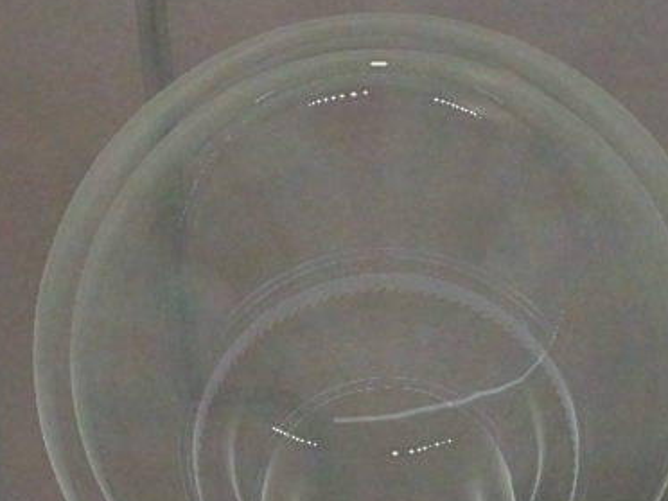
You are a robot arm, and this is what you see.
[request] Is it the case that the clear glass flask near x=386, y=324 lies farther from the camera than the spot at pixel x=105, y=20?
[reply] nope
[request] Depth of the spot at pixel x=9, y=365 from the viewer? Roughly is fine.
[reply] 20 centimeters
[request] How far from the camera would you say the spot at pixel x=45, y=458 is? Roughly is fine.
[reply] 20 centimeters
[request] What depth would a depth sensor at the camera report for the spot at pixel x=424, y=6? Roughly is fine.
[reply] 18 centimeters
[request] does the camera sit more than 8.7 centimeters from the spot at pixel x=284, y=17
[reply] yep
